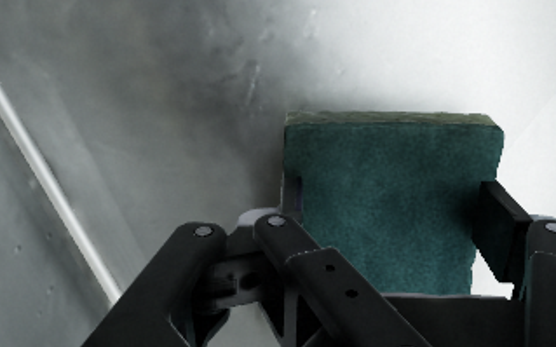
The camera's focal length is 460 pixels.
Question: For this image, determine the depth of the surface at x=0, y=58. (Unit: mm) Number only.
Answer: 166

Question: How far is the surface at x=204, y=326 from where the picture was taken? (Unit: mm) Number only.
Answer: 116

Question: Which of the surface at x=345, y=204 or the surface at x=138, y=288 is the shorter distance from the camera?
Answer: surface at x=138, y=288

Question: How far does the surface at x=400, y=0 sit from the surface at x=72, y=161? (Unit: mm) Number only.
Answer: 137

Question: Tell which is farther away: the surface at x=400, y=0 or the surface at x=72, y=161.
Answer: surface at x=72, y=161

